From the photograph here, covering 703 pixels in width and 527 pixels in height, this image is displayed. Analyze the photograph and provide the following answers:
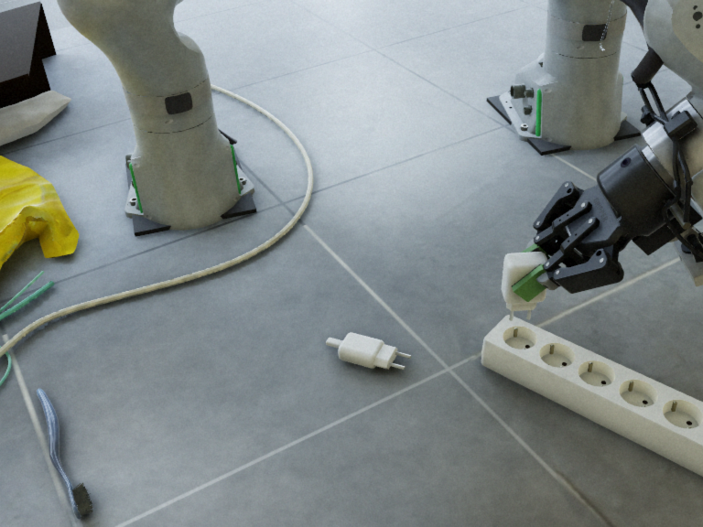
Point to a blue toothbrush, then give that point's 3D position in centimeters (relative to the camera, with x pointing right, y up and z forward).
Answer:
(79,501), at (-24.9, -21.8, 73.5)

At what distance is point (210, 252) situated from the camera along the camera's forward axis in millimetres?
1063

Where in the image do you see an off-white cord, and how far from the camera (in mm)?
[147,288], 995 mm

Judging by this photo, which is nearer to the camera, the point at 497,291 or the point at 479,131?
the point at 497,291

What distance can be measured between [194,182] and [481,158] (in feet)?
1.43

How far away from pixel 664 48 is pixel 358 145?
2.156 feet

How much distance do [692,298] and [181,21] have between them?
1.27 metres

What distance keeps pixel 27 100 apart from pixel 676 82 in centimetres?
113.9

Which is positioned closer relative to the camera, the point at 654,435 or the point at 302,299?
the point at 654,435

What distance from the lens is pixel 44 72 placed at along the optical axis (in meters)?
1.47

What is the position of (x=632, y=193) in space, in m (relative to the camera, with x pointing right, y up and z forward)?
(0.249, 0.062, 0.712)

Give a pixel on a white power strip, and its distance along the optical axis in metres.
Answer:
(562, 381), 0.799 metres

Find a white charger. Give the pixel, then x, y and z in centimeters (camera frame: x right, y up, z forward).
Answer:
[517, 266], at (16.2, -0.3, 78.1)

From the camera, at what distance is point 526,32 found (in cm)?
161.3

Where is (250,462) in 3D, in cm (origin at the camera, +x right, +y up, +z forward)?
(-9.8, -19.3, 77.8)

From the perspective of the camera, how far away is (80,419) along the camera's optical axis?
83.5 cm

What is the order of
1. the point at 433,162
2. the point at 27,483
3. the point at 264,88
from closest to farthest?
the point at 27,483, the point at 433,162, the point at 264,88

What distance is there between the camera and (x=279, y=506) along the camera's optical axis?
736 mm

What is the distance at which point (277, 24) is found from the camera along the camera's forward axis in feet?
5.66

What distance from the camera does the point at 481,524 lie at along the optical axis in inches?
27.90

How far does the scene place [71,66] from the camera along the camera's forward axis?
159.9cm
